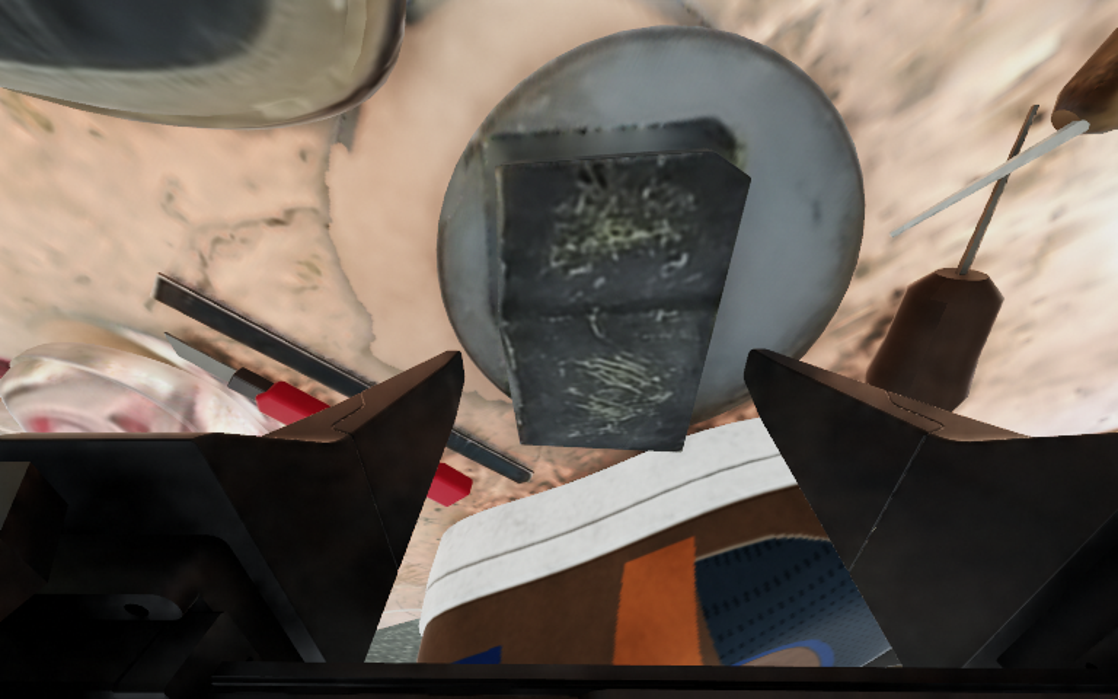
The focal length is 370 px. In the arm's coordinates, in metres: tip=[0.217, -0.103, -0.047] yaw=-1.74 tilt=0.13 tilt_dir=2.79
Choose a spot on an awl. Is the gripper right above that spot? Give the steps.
Awl: pixel (1093, 112)
Where the gripper would land: (601, 346)
Error right in the image ≈ 0.113 m
Error up in the image ≈ 0.065 m
Image right, in the arm's axes = (cos(yaw), sin(yaw)) = (cos(-1.74), sin(-1.74)) = (-0.168, -0.986)
Image up, in the arm's axes = (-sin(yaw), cos(yaw)) = (0.986, -0.168)
Move = error right × image right + error up × image up = 0.113 × (-0.168, -0.986) + 0.065 × (0.986, -0.168) = (0.045, -0.122) m
Target = tip + move = (0.217, -0.103) + (0.045, -0.122) = (0.262, -0.225) m
Distance to move = √(0.045² + (-0.122)²) = 0.130 m
Lined up (within 0.02 m)? 0.130 ≥ 0.02, so no
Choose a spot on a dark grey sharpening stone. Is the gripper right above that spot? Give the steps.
Dark grey sharpening stone: pixel (580, 321)
Where the gripper would land: (601, 346)
Error right in the image ≈ -0.007 m
Error up in the image ≈ 0.010 m
Image right, in the arm's axes = (cos(yaw), sin(yaw)) = (cos(-1.74), sin(-1.74)) = (-0.168, -0.986)
Image up, in the arm's axes = (-sin(yaw), cos(yaw)) = (0.986, -0.168)
Move = error right × image right + error up × image up = -0.007 × (-0.168, -0.986) + 0.010 × (0.986, -0.168) = (0.011, 0.005) m
Target = tip + move = (0.217, -0.103) + (0.011, 0.005) = (0.228, -0.098) m
Distance to move = √(0.011² + 0.005²) = 0.012 m
Lined up (within 0.02 m)? 0.012 < 0.02, so yes
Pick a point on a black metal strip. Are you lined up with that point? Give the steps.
Black metal strip: pixel (248, 337)
Where the gripper would land: (601, 346)
Error right in the image ≈ -0.139 m
Error up in the image ≈ -0.010 m, after correcting for the viewing angle (in raw pixels, the point is above the landing spot)
Image right, in the arm's axes = (cos(yaw), sin(yaw)) = (cos(-1.74), sin(-1.74)) = (-0.168, -0.986)
Image up, in the arm's axes = (-sin(yaw), cos(yaw)) = (0.986, -0.168)
Move = error right × image right + error up × image up = -0.139 × (-0.168, -0.986) + (-0.010) × (0.986, -0.168) = (0.013, 0.139) m
Target = tip + move = (0.217, -0.103) + (0.013, 0.139) = (0.230, 0.036) m
Distance to move = √(0.013² + 0.139²) = 0.140 m
Lined up (within 0.02 m)? 0.140 ≥ 0.02, so no
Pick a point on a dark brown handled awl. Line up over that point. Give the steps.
Dark brown handled awl: pixel (936, 321)
Where the gripper would land: (601, 346)
Error right in the image ≈ 0.104 m
Error up in the image ≈ 0.011 m
Image right, in the arm's axes = (cos(yaw), sin(yaw)) = (cos(-1.74), sin(-1.74)) = (-0.168, -0.986)
Image up, in the arm's axes = (-sin(yaw), cos(yaw)) = (0.986, -0.168)
Move = error right × image right + error up × image up = 0.104 × (-0.168, -0.986) + 0.011 × (0.986, -0.168) = (-0.007, -0.104) m
Target = tip + move = (0.217, -0.103) + (-0.007, -0.104) = (0.210, -0.207) m
Distance to move = √((-0.007)² + (-0.104)²) = 0.104 m
Lined up already (within 0.02 m)? 0.104 ≥ 0.02, so no
